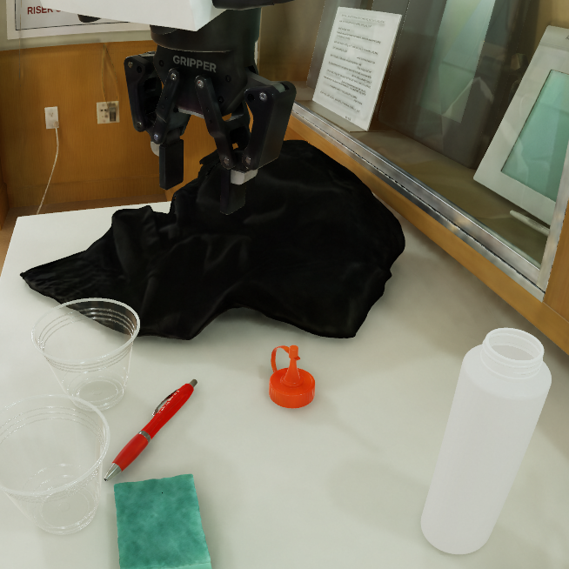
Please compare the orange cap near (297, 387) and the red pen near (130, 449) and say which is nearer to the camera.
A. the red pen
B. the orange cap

A.

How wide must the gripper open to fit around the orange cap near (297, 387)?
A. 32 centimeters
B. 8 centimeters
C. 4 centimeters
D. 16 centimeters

C.

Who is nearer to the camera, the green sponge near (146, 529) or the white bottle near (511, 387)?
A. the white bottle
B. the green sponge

A.

